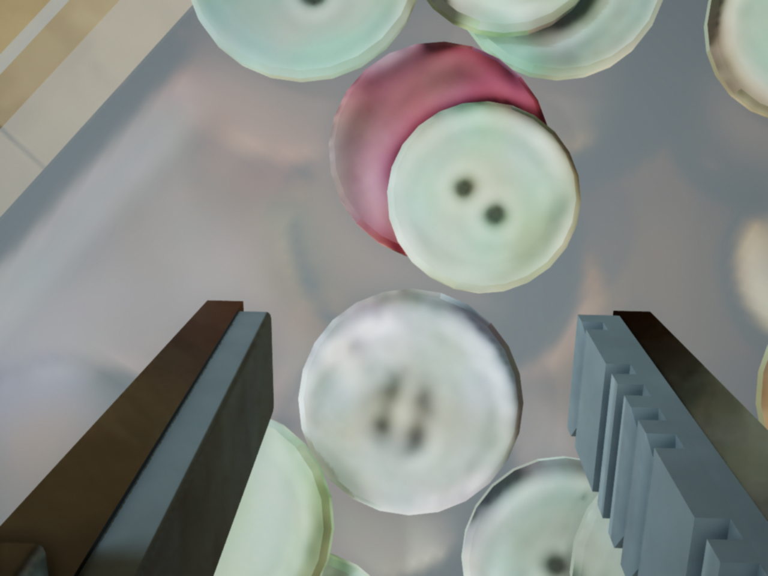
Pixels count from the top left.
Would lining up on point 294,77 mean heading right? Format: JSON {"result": false}
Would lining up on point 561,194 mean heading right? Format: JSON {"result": true}
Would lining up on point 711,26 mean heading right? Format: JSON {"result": true}
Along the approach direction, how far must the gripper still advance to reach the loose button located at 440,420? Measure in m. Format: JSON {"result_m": 0.009}
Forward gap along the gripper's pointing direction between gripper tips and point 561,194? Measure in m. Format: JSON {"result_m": 0.015}
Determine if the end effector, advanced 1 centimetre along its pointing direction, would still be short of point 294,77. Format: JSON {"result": true}
